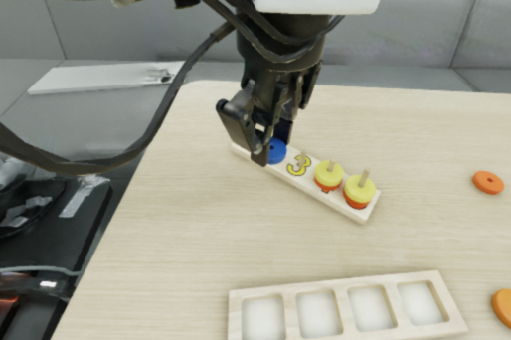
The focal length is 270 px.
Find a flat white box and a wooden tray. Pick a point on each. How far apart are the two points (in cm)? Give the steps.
Flat white box: pixel (112, 74), depth ≈ 97.0 cm
Wooden tray: pixel (267, 317), depth ≈ 25.1 cm
Difference across the image ≈ 71.7 cm
Depth difference = 97.0 − 25.1 = 71.9 cm
Straight-line distance = √(difference across the image² + depth difference²) = √(71.7² + 71.9²) = 101.5 cm
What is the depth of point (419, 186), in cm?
37.9
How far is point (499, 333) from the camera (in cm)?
25.4
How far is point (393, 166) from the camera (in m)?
0.404
